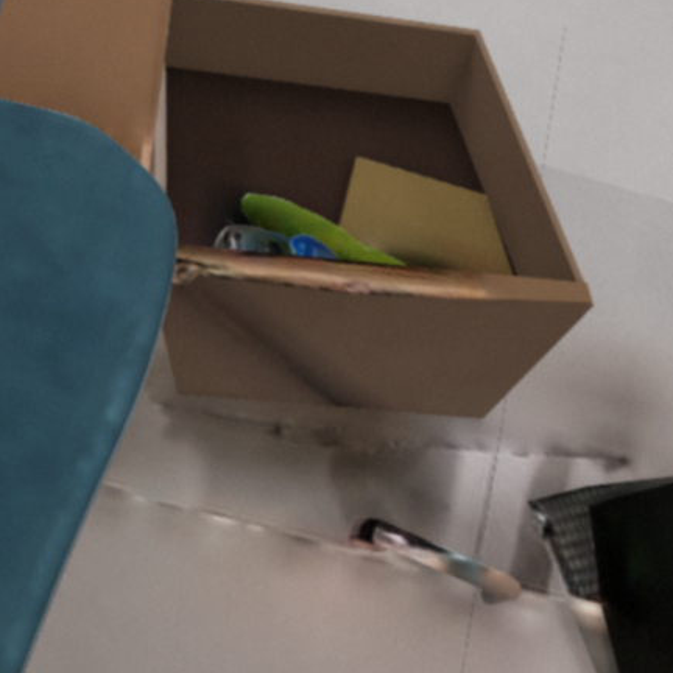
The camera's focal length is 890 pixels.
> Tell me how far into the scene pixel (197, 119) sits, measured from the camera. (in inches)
approx. 36.4 inches
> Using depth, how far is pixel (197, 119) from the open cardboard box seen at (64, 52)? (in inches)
approx. 6.2 inches
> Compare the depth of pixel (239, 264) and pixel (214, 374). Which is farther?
pixel (214, 374)
